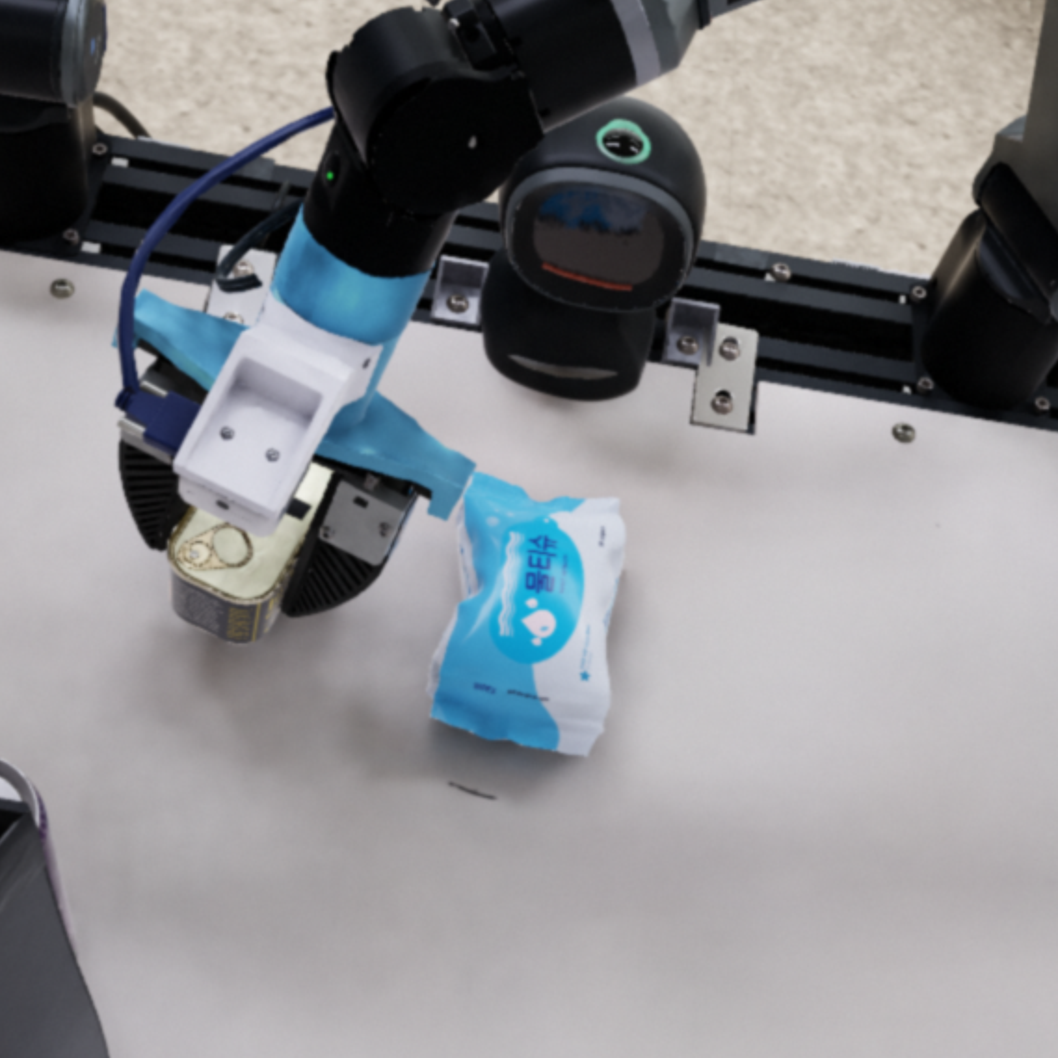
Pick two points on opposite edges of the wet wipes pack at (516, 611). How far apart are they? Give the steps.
True span ≈ 7.1 cm
Endpoints: (461, 602), (607, 627)
Span in the image = √((607 − 461)² + (627 − 602)²) = 148 px
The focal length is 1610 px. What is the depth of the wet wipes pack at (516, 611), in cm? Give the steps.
Depth = focal length × true span ÷ span in the image = 1610 × 7.1 ÷ 148 = 77.2 cm
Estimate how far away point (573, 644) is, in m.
0.75
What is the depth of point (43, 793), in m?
0.74
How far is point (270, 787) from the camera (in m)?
0.75
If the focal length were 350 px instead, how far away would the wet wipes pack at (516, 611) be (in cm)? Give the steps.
Depth = focal length × true span ÷ span in the image = 350 × 7.1 ÷ 148 = 16.8 cm
